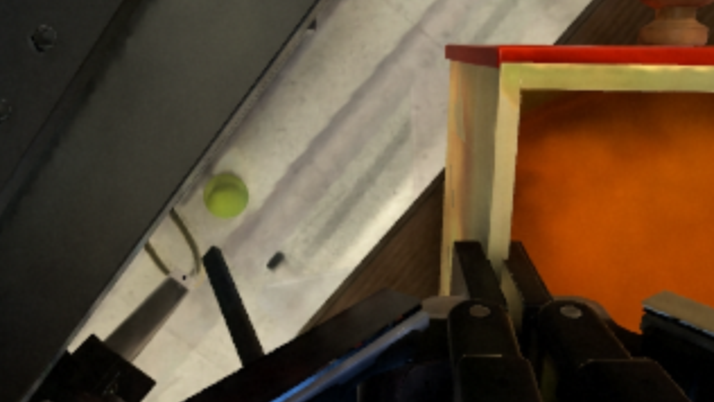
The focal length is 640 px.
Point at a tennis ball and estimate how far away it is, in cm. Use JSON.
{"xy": [218, 197], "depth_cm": 90.1}
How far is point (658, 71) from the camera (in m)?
0.14
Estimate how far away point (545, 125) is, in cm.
18.3
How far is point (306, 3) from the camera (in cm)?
18.7
